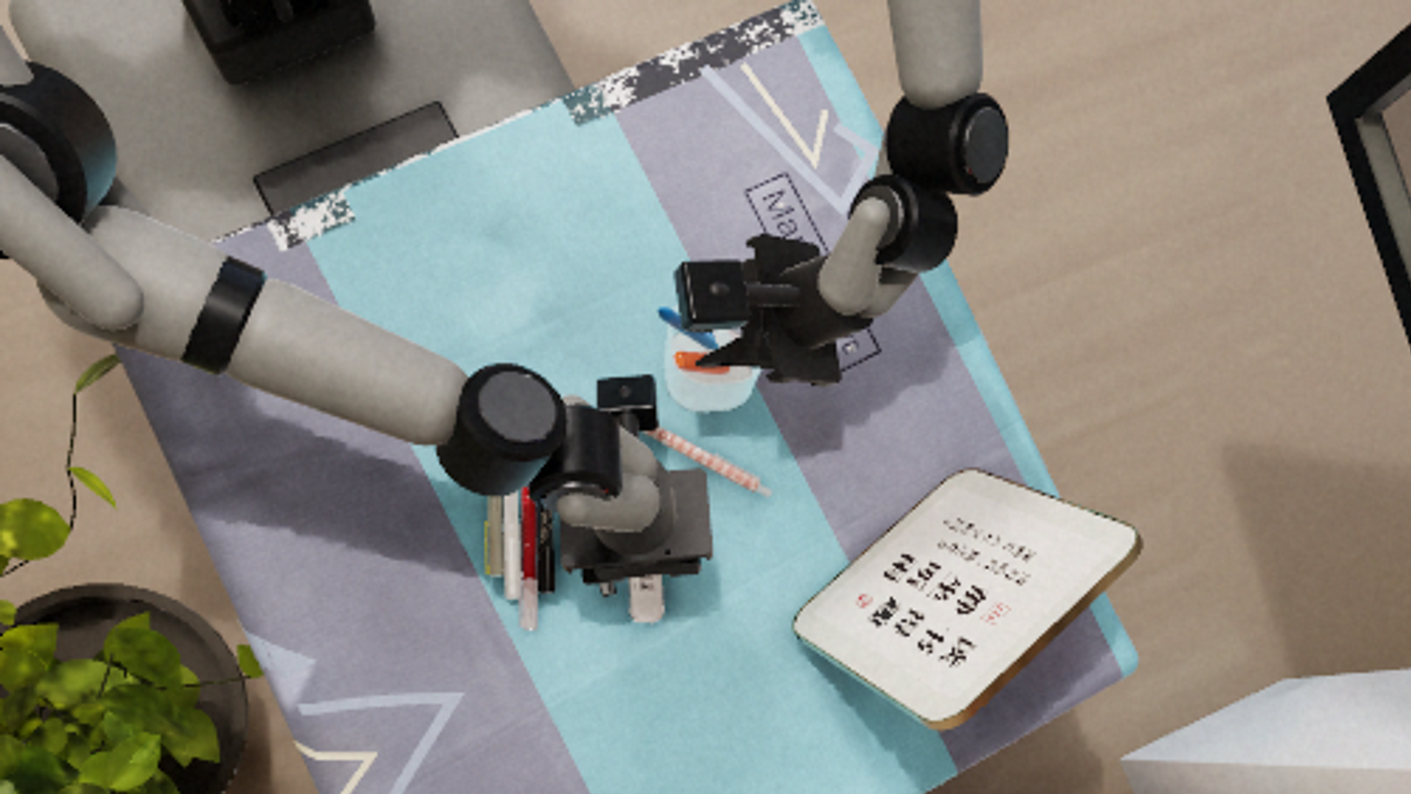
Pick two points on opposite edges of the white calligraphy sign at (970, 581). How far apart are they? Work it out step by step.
Physical span ~ 19.7 cm
Edge pixels: (864, 683), (1058, 498)
Span in pixels = sqrt((1058 - 864)**2 + (683 - 498)**2) = 268 px
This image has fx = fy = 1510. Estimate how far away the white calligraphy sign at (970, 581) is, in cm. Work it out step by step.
Depth = focal length * physical span / span in pixels = 1510 * 19.7 / 268 = 111.0 cm
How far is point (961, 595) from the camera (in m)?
1.074
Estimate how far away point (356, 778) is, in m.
1.101
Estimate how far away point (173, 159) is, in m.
1.486
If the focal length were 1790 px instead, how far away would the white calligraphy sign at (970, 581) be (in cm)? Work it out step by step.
Depth = focal length * physical span / span in pixels = 1790 * 19.7 / 268 = 131.6 cm
